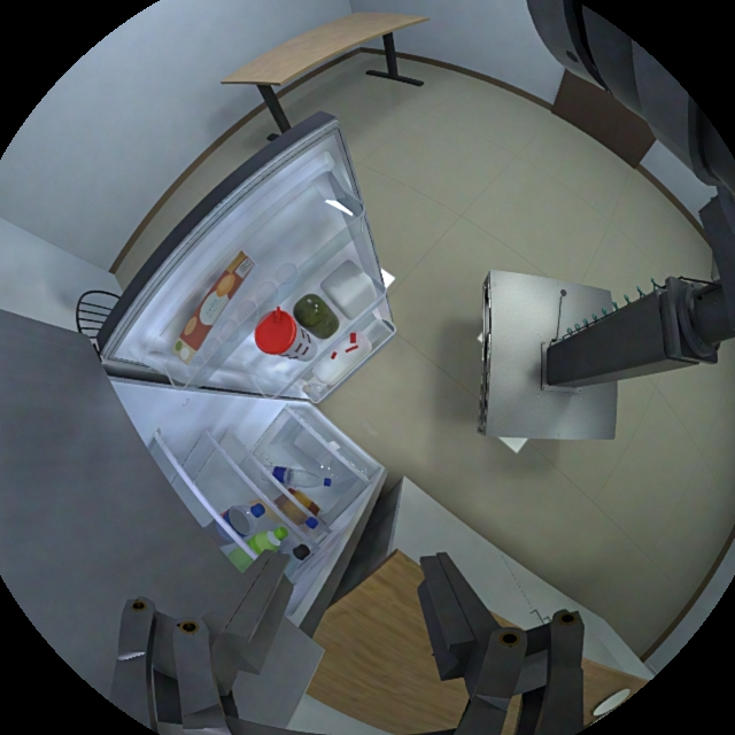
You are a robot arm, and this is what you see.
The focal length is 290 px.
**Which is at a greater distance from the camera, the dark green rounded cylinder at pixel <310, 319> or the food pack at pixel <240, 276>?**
The dark green rounded cylinder.

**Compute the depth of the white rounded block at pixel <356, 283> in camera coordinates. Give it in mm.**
665 millimetres.

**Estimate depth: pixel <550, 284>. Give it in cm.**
93 centimetres.

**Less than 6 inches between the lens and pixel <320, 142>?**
No.

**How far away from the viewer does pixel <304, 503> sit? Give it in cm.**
100 centimetres.

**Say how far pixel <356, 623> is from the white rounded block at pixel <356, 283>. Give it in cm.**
80 centimetres.

